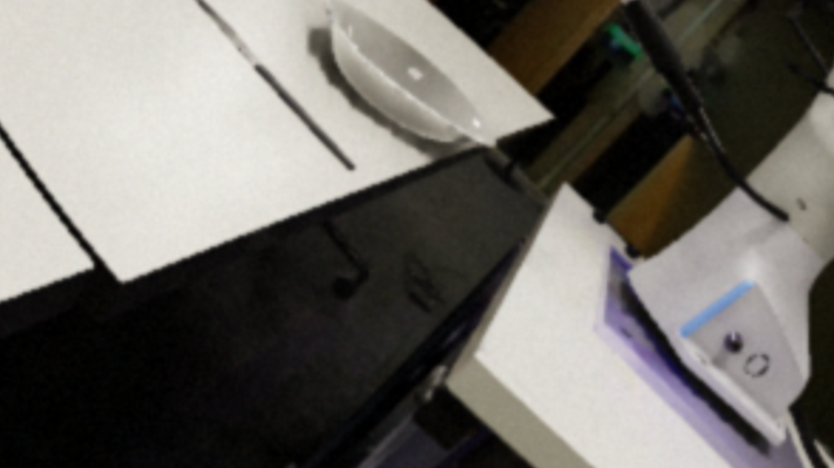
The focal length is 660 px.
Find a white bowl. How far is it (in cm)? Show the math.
Pixel: (356, 55)
Edges: (331, 27), (478, 144)
Size in the image = √((478 − 331)² + (144 − 27)²) = 188 px
True size ≈ 17.1 cm
Depth = focal length × true size ÷ size in the image = 660 × 17.1 ÷ 188 = 60.0 cm
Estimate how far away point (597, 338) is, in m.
0.485
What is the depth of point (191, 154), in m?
0.320
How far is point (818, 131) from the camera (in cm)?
50.5
